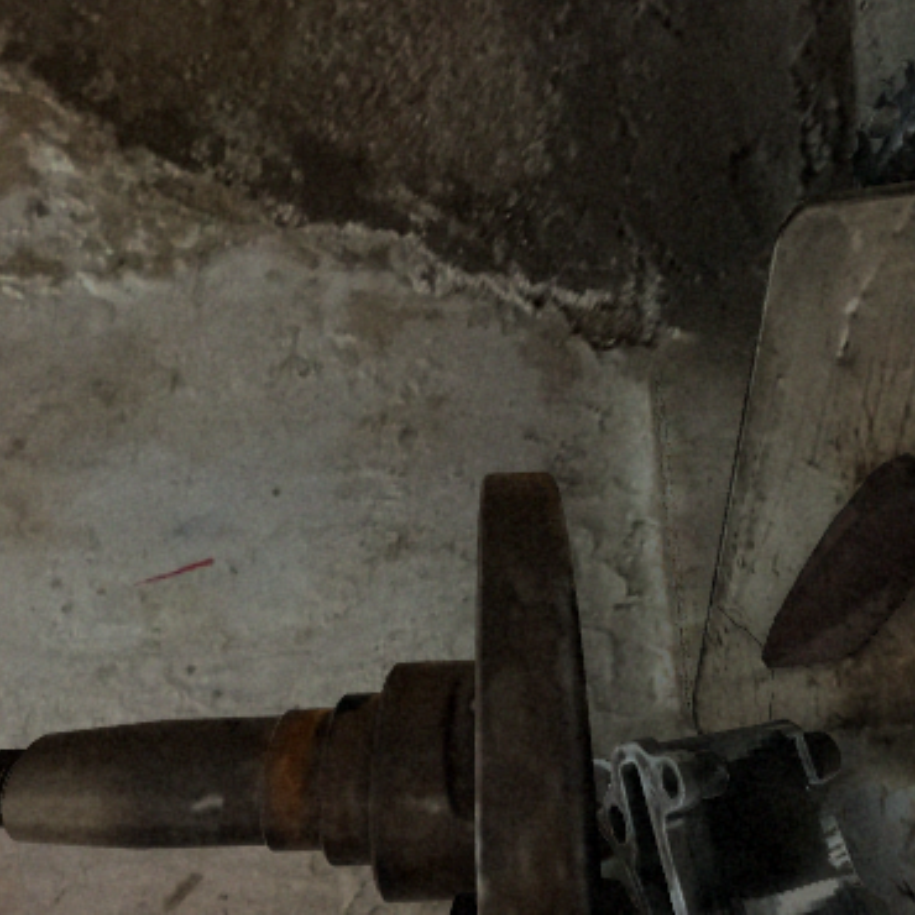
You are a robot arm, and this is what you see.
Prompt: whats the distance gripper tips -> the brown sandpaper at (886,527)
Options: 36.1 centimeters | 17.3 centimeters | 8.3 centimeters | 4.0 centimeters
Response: 17.3 centimeters

